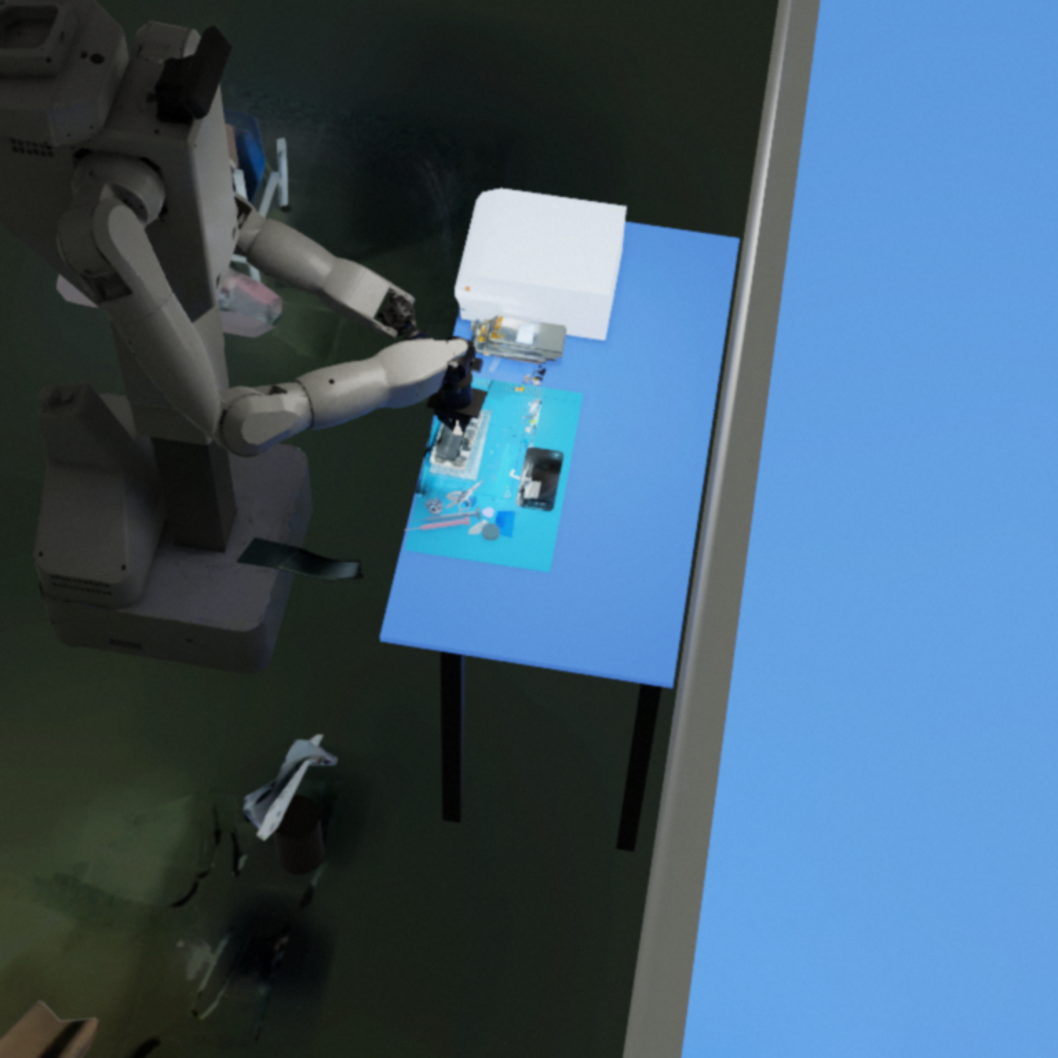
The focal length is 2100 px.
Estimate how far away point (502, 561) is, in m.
3.980
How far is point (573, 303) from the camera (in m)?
4.190
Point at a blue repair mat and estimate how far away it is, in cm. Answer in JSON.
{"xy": [555, 407], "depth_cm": 418.5}
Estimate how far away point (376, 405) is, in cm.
383.0
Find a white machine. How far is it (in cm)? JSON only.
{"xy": [555, 245], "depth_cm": 421.8}
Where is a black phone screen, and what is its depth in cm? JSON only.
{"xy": [537, 470], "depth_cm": 409.5}
